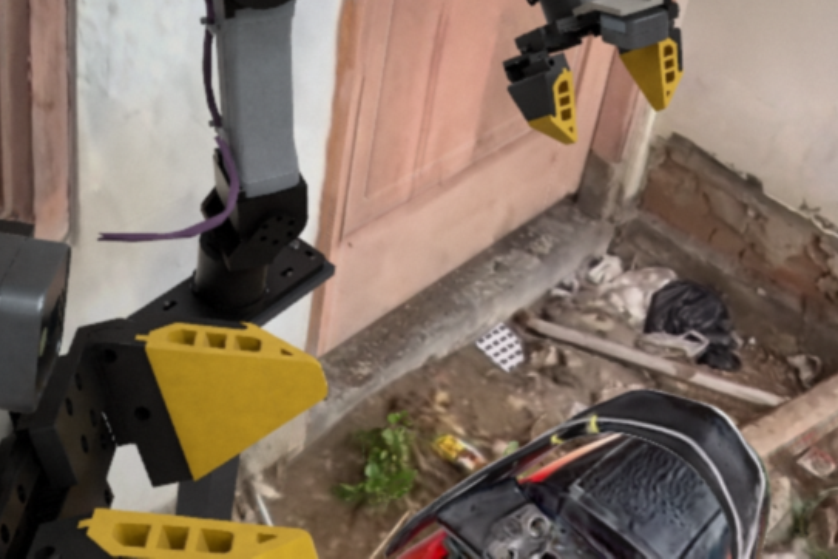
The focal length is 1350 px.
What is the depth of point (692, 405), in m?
1.095
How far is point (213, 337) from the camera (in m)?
0.491
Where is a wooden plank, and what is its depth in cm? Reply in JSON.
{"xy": [804, 423], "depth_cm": 232.3}
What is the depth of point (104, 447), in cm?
48.0
